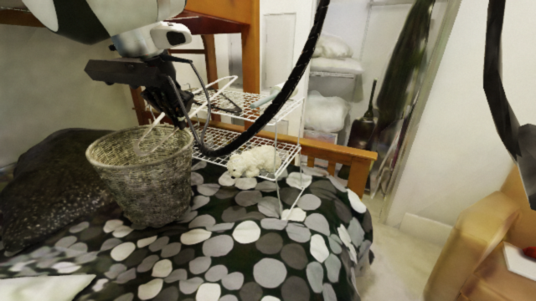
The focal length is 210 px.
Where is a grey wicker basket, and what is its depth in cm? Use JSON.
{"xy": [149, 210], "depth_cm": 63.4}
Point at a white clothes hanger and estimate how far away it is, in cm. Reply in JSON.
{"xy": [161, 141], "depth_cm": 46.4}
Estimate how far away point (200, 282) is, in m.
0.511
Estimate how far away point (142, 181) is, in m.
0.566
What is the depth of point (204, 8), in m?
0.678
